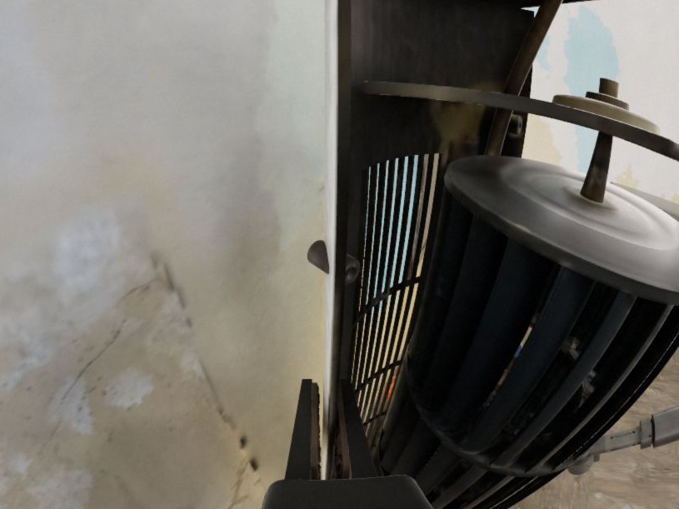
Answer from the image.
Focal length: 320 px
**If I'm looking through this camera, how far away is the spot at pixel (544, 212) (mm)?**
57 mm.

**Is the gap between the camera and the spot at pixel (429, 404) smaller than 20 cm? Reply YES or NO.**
YES.

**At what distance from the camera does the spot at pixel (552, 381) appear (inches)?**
5.1 in.

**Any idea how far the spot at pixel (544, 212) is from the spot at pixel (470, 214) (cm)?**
1.8 cm.

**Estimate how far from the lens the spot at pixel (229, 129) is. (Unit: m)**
0.162 m.

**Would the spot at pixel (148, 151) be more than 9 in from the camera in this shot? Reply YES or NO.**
NO.

